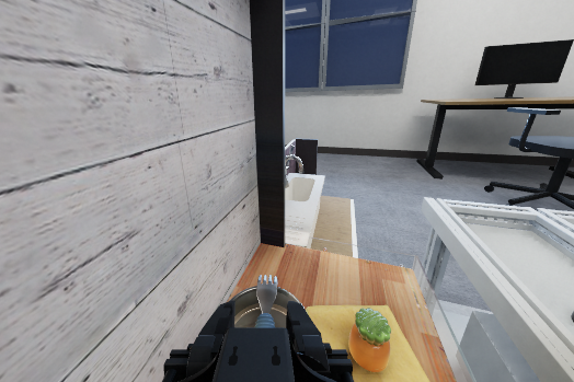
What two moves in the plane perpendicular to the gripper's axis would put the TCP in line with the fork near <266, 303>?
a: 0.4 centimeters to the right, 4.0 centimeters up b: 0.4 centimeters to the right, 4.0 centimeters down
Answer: b: 0.4 centimeters to the right, 4.0 centimeters down
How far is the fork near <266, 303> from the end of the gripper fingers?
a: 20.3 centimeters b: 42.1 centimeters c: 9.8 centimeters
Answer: c: 9.8 centimeters
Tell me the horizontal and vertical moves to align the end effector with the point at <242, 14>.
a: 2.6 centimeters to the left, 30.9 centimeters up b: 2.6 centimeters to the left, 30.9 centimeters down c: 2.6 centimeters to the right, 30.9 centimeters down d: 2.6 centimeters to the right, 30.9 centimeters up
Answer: a: 2.6 centimeters to the left, 30.9 centimeters up
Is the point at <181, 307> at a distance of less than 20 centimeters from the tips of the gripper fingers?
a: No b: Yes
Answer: b: Yes
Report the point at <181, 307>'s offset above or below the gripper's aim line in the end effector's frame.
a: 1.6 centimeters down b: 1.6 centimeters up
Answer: a: 1.6 centimeters down
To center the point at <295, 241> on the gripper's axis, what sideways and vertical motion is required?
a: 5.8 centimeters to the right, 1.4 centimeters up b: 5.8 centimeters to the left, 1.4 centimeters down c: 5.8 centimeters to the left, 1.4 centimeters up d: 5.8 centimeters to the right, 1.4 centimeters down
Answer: d: 5.8 centimeters to the right, 1.4 centimeters down
